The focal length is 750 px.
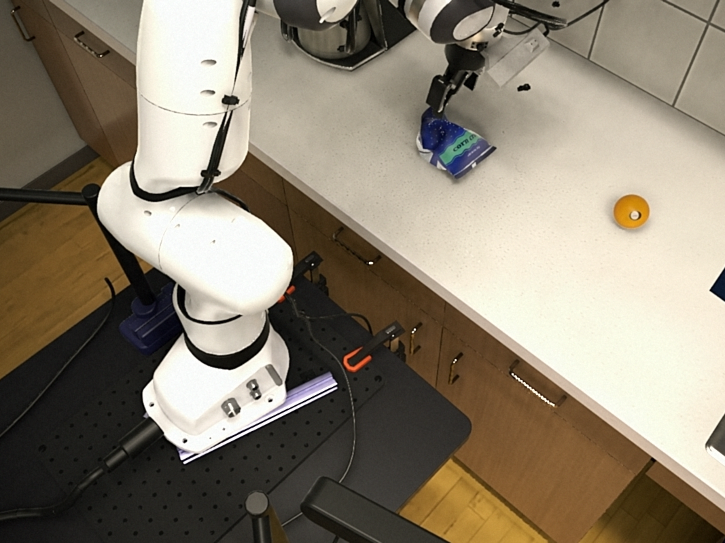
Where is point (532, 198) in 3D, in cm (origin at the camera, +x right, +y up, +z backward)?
(30.9, 13.3, -135.4)

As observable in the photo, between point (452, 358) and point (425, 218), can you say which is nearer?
point (425, 218)

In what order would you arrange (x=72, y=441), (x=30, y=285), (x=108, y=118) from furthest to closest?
(x=30, y=285)
(x=108, y=118)
(x=72, y=441)

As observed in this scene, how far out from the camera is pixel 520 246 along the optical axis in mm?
1297

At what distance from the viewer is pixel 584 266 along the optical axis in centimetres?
127.1

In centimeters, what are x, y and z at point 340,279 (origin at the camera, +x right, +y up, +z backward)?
(-5.0, -1.9, -167.5)

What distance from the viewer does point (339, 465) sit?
1.121m

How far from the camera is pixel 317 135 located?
1.455m

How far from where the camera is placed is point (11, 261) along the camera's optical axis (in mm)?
2381

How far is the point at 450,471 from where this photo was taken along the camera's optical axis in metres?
1.964

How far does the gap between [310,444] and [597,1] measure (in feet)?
3.272

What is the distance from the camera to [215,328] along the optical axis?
0.951m

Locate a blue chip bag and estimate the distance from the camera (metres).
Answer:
(436,139), 1.376 metres

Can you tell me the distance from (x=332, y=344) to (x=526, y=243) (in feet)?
1.259

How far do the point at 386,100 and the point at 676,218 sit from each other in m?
0.598

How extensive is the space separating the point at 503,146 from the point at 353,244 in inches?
13.66

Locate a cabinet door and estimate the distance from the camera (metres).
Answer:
(527, 463), 1.584 metres

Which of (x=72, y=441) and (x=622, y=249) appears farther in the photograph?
(x=622, y=249)

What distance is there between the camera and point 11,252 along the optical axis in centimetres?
240.1
